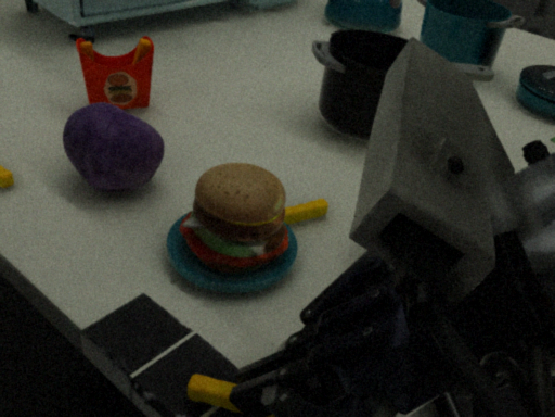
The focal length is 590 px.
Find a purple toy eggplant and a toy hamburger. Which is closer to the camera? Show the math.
Purple toy eggplant: at (104, 140), depth ~ 46.7 cm
Toy hamburger: at (239, 192), depth ~ 39.6 cm
Compare the depths: 39.6 < 46.7
Closer: toy hamburger
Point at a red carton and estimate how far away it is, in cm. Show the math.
Pixel: (107, 81)
Opposite edges: (82, 74), (151, 71)
Apparent span = sqrt((151 - 82)**2 + (74 - 71)**2) = 69 px
Physical span ~ 6.8 cm
Depth = focal length * physical span / apparent span = 590 * 6.8 / 69 = 58.1 cm
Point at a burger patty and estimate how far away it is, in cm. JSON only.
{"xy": [222, 226], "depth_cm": 40.1}
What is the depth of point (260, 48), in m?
0.813
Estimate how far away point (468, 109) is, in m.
0.232
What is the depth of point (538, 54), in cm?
91.0
